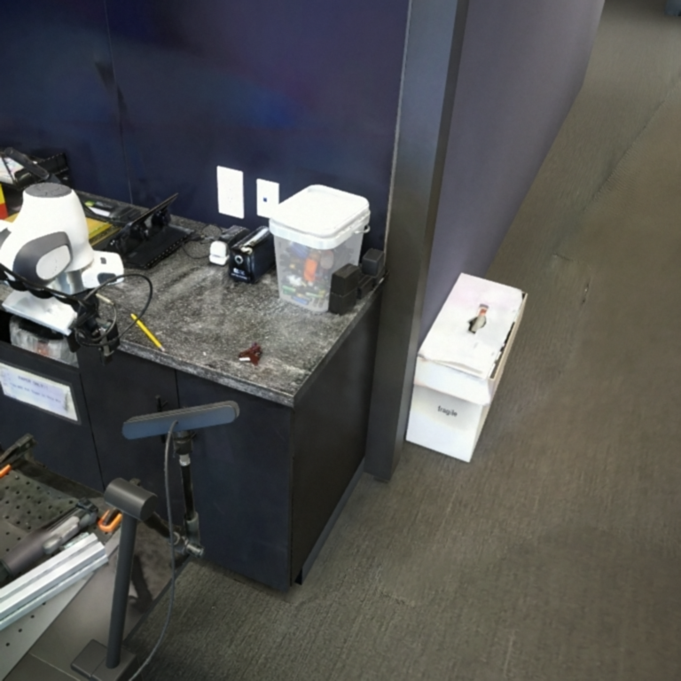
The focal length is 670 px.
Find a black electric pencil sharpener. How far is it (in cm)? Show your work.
Pixel: (261, 249)
Endpoints: (241, 241), (265, 274)
Apparent span = √((265 − 241)² + (274 − 241)²) = 41 px
Physical span ≈ 11.5 cm
Depth = focal length × physical span ÷ apparent span = 670 × 11.5 ÷ 41 = 187.9 cm
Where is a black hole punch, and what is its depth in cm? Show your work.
Pixel: (152, 251)
Endpoints: (138, 217), (166, 257)
Apparent span = √((166 − 138)² + (257 − 217)²) = 49 px
Physical span ≈ 14.3 cm
Depth = focal length × physical span ÷ apparent span = 670 × 14.3 ÷ 49 = 195.5 cm
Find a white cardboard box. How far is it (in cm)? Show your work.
Pixel: (436, 428)
Endpoints: (409, 413), (479, 434)
Apparent span = √((479 − 409)² + (434 − 413)²) = 73 px
Physical span ≈ 27.3 cm
Depth = focal length × physical span ÷ apparent span = 670 × 27.3 ÷ 73 = 250.6 cm
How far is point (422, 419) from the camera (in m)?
2.528
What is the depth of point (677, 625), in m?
2.038
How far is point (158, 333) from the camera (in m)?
1.653
